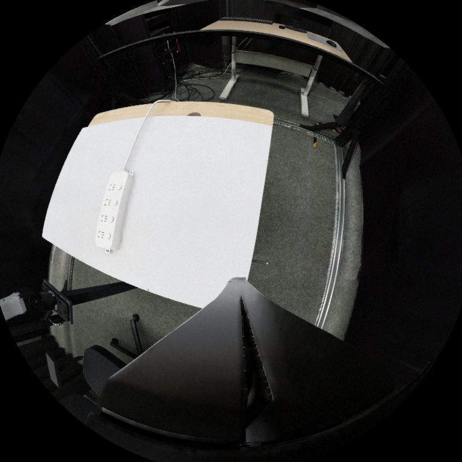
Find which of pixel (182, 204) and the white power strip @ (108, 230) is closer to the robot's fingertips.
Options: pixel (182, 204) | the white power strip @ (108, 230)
pixel (182, 204)
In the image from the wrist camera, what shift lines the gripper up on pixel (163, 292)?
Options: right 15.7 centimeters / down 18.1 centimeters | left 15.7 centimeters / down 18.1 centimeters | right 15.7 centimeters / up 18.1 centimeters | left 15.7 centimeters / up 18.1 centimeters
left 15.7 centimeters / down 18.1 centimeters
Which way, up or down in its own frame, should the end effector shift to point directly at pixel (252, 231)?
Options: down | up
down
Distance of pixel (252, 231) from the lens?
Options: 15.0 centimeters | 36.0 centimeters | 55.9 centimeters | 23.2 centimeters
36.0 centimeters
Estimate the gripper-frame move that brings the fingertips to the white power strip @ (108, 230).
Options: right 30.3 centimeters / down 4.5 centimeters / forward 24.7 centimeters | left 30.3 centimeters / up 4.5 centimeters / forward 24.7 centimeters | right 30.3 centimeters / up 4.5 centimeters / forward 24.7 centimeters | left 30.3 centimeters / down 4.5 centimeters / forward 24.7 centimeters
left 30.3 centimeters / down 4.5 centimeters / forward 24.7 centimeters
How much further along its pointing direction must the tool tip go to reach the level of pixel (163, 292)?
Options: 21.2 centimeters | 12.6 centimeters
21.2 centimeters
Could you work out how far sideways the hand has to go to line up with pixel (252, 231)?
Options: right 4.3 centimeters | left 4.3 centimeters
right 4.3 centimeters
